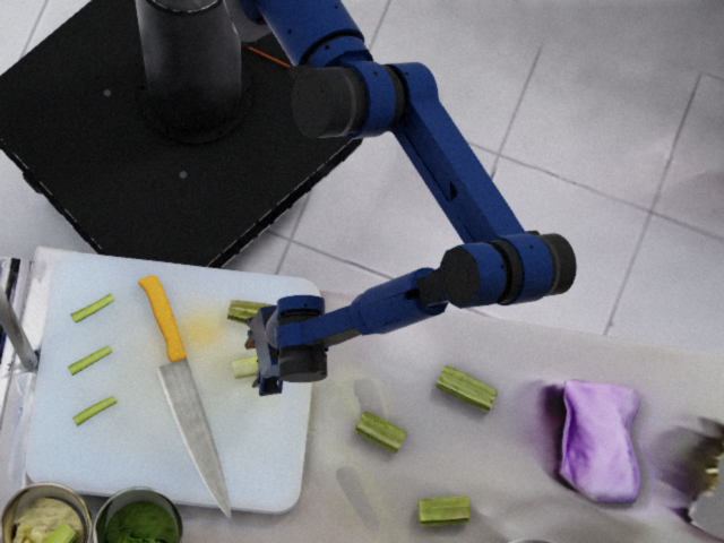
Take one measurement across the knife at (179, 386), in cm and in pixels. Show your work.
Physical size ≈ 34.3 cm
Opposite edges: (144, 277), (217, 504)
Size in the image = √((217 - 144)² + (504 - 277)²) = 238 px
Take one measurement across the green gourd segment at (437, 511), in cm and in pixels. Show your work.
Physical size ≈ 7.2 cm
Opposite edges: (418, 513), (469, 509)
Size in the image = √((469 - 418)² + (513 - 509)²) = 51 px
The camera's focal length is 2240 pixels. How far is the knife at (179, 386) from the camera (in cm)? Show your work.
Depth = focal length × physical size / size in the image = 2240 × 34.3 / 238 = 322.8 cm
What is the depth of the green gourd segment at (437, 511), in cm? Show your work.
Depth = focal length × physical size / size in the image = 2240 × 7.2 / 51 = 316.2 cm
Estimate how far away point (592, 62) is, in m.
4.30
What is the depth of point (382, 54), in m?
4.28
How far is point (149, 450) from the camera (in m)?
3.20
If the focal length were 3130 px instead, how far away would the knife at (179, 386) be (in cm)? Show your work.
Depth = focal length × physical size / size in the image = 3130 × 34.3 / 238 = 451.1 cm
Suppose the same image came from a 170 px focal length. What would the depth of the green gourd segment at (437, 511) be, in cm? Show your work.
Depth = focal length × physical size / size in the image = 170 × 7.2 / 51 = 24.0 cm
